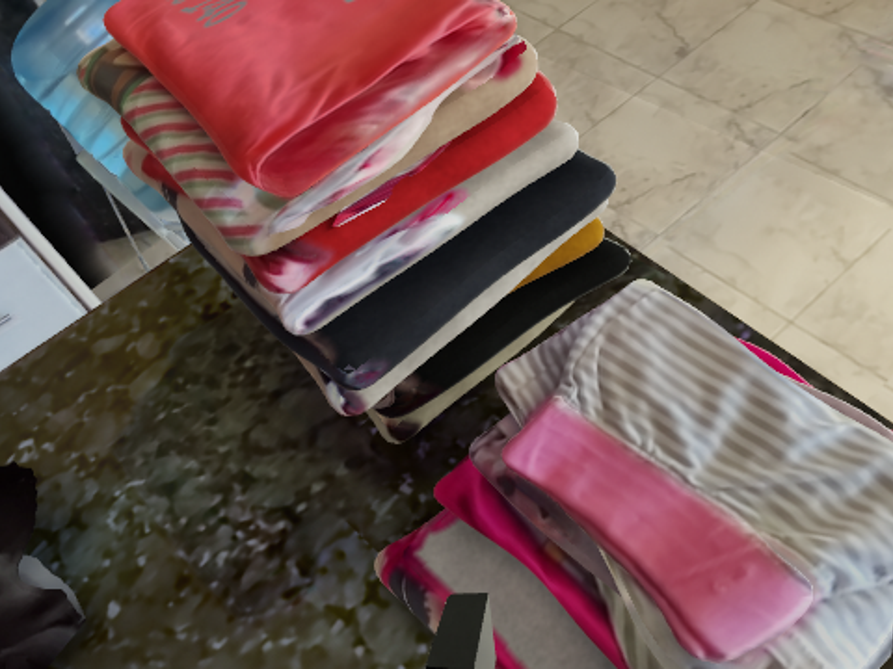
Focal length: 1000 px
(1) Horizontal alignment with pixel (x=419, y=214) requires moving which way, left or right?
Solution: Left
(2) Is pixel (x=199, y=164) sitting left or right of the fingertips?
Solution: Left
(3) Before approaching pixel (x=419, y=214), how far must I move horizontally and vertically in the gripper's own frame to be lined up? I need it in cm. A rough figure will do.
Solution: Left: 11 centimeters / down: 2 centimeters
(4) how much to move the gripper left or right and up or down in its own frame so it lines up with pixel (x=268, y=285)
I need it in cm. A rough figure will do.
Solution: Left: 17 centimeters / down: 4 centimeters
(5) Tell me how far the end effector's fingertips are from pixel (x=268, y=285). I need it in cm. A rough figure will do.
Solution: 34 centimeters
